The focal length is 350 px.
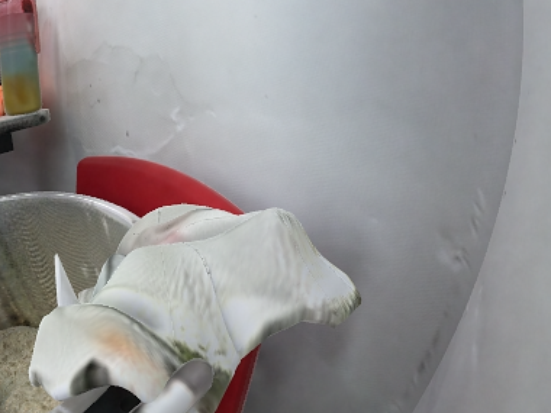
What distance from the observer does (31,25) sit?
0.405 metres

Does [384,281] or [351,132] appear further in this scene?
[384,281]

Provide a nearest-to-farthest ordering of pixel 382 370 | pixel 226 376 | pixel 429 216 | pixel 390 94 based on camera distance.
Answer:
pixel 226 376, pixel 390 94, pixel 429 216, pixel 382 370

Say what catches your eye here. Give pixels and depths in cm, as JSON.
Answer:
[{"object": "water bottle", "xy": [22, 36], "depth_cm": 39.6}, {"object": "white cloth", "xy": [176, 267], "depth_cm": 13.5}]

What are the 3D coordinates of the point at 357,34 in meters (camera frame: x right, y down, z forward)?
(0.080, -0.157, 0.295)

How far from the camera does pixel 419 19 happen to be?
26.5cm

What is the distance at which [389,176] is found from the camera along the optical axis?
1.079ft

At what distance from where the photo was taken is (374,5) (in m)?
0.277

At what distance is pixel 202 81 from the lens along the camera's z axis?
386mm

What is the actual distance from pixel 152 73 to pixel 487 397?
0.472 meters

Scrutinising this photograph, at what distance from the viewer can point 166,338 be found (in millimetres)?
117

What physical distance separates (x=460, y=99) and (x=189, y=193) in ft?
0.809

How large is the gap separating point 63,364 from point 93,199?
0.253 metres

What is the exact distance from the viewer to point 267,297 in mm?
141

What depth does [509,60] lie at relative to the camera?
0.241 metres

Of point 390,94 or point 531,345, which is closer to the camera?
point 531,345

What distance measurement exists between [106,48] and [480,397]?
1.877ft

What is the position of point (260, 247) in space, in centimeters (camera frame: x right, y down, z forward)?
(-0.6, 1.6, 14.1)
